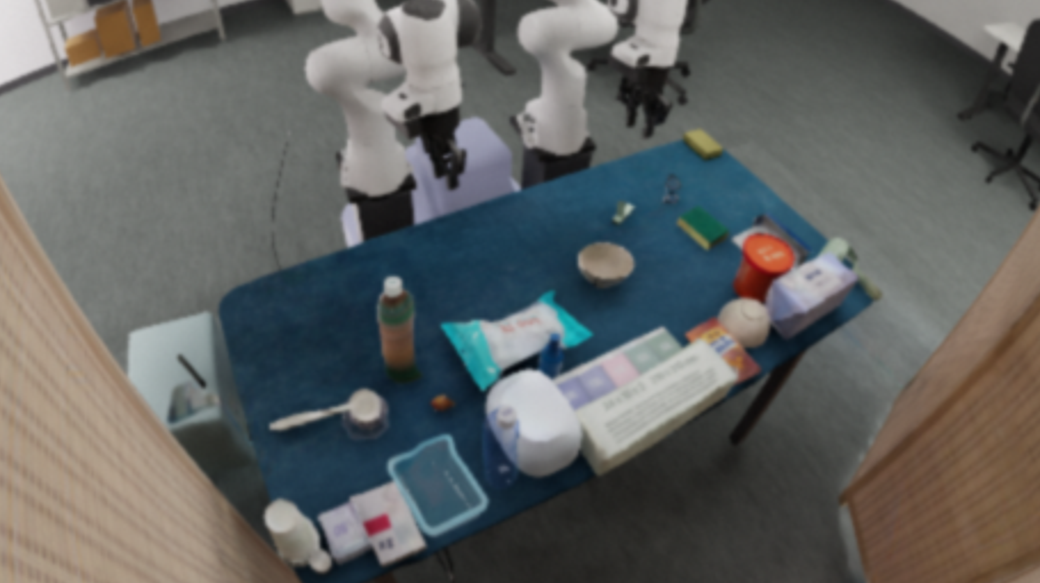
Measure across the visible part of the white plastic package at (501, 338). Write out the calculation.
Actual size ≈ 22.5 cm
Endpoints: (461, 358), (563, 308)
Size in the image = sqrt((563 - 461)^2 + (358 - 308)^2) = 114 px
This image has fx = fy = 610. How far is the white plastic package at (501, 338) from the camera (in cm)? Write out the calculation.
Distance = focal length * actual size / size in the image = 610 * 22.5 / 114 = 120.4 cm
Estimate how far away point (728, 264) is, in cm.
132.6
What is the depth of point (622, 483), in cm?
173.7
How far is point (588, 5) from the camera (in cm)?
134.5
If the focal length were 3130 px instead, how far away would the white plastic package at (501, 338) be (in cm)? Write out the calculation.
Distance = focal length * actual size / size in the image = 3130 * 22.5 / 114 = 617.8 cm
